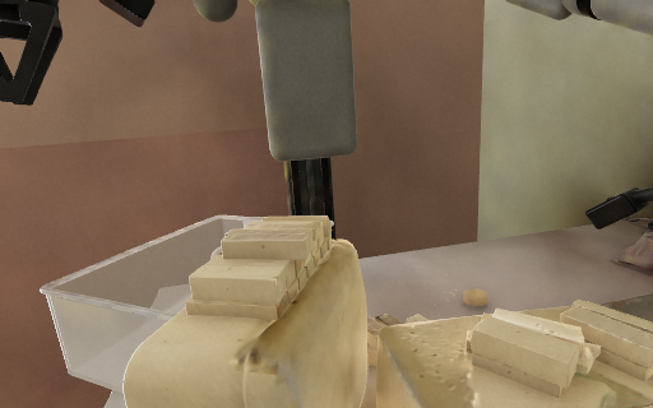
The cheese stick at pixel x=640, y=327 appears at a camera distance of 22 cm.
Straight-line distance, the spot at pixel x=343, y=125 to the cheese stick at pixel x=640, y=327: 56 cm.
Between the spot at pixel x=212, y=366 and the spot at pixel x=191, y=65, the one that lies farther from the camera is the spot at pixel x=191, y=65.
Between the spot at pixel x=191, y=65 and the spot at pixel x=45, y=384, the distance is 98 cm.
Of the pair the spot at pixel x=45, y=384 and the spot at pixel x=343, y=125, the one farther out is the spot at pixel x=45, y=384.
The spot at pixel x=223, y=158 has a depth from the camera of 105 cm.
